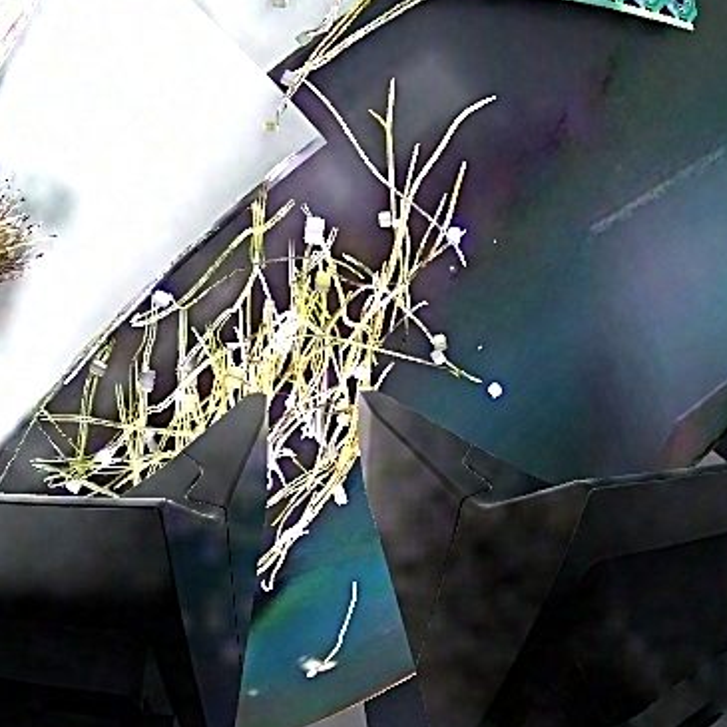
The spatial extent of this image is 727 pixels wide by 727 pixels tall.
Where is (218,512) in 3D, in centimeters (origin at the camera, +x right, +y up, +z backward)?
(-1.6, -1.7, -5.6)

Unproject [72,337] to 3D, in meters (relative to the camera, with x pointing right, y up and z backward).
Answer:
(-0.105, 0.011, -0.168)

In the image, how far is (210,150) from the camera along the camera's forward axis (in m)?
0.16

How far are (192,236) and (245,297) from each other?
0.03 meters

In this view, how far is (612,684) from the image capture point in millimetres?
37

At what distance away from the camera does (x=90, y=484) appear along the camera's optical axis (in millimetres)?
185

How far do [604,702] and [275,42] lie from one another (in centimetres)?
18.6

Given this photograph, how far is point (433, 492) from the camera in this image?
7.2 cm

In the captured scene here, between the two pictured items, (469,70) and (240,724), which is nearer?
(469,70)

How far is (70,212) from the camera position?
0.507 feet

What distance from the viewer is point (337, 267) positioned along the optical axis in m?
0.18

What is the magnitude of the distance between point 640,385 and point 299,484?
16.1 cm

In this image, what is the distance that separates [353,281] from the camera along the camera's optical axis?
18.0 centimetres

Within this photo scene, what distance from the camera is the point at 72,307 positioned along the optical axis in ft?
0.54

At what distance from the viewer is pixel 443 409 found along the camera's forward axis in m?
0.21

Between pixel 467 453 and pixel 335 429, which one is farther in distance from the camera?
pixel 335 429

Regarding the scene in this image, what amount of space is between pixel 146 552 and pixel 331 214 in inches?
6.06

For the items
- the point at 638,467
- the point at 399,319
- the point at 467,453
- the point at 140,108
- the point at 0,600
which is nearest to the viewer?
the point at 0,600

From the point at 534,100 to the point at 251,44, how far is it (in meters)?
0.10

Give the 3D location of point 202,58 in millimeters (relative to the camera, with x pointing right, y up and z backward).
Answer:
(-49, 103, -147)

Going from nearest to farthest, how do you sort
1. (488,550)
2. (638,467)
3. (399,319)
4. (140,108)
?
(488,550)
(140,108)
(399,319)
(638,467)

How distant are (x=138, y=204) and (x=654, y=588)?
173mm

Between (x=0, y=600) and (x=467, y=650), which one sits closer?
(x=0, y=600)
